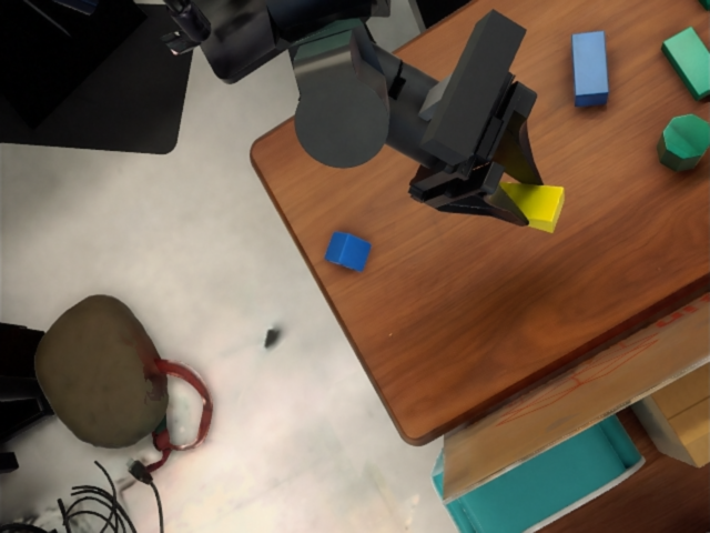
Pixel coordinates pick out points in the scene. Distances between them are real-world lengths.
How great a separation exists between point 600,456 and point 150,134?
1.305 m

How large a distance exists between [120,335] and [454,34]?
3.309 feet

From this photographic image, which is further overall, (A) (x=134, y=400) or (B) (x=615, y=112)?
(A) (x=134, y=400)

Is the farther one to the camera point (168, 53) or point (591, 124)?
point (168, 53)

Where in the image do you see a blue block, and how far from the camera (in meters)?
[588,56], 0.718 meters

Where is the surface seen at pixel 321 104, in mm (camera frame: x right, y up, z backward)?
(-20, 96, -471)

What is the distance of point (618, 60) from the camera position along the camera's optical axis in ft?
2.432

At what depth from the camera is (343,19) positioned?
515 millimetres

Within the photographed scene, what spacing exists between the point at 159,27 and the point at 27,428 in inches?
35.22

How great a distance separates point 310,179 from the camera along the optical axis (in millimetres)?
794

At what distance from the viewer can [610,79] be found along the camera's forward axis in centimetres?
74.0

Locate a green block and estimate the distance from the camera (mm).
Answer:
[673, 149], 677 mm

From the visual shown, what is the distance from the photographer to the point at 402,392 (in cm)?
73.6

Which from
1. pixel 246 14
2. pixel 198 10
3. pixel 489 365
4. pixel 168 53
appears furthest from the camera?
pixel 168 53

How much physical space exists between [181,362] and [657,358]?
1121mm

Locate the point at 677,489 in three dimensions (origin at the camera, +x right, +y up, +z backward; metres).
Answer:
(0.323, -0.223, -0.796)

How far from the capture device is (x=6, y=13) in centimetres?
158.9

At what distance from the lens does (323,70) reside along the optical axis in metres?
0.461

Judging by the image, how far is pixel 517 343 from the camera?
720 millimetres
